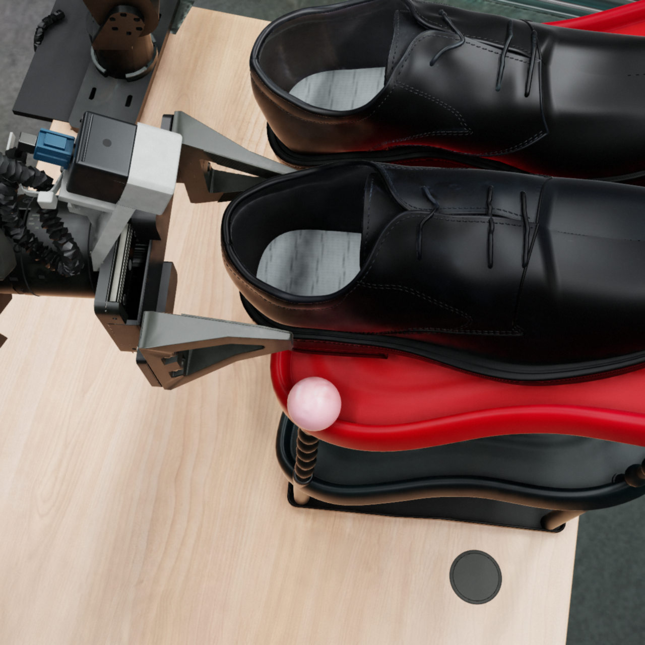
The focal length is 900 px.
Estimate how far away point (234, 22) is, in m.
1.011
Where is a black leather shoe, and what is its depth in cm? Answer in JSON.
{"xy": [523, 307], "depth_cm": 44.6}
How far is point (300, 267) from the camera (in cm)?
52.6
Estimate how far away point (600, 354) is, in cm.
46.3
